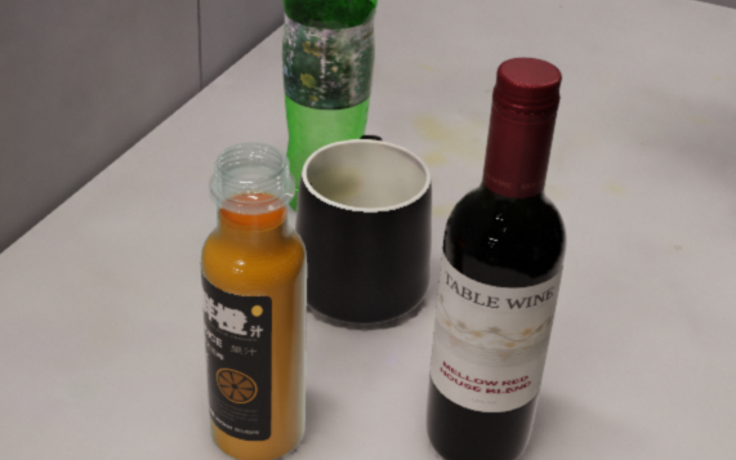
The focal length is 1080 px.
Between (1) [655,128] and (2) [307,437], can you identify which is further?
(1) [655,128]

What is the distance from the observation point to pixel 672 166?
87.1cm

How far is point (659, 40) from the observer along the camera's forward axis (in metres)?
1.053

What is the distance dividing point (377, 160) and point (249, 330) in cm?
21.3

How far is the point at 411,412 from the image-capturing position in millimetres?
639

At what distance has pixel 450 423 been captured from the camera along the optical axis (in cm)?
58.5

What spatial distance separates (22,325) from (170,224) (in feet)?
0.450

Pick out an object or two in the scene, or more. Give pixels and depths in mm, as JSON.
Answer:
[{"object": "dark red wine bottle", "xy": [508, 344], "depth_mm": 541}, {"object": "black mug", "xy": [338, 226], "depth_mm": 653}, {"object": "orange juice bottle", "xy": [250, 223], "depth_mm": 512}]

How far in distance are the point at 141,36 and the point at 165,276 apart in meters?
0.211

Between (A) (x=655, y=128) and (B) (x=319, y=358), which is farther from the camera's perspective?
(A) (x=655, y=128)

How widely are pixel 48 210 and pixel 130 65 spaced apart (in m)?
0.131

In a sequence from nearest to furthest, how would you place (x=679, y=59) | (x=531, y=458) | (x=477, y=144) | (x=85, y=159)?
(x=531, y=458) → (x=85, y=159) → (x=477, y=144) → (x=679, y=59)

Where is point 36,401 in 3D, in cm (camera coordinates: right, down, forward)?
(-19.5, 10.1, 63.2)

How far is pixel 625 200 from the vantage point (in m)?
0.829

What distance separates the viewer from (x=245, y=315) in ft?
1.752

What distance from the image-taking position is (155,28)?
0.847 meters

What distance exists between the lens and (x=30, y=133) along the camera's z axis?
0.741m

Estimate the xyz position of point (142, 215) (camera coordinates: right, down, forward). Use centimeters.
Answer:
(-16.4, -1.0, 78.4)
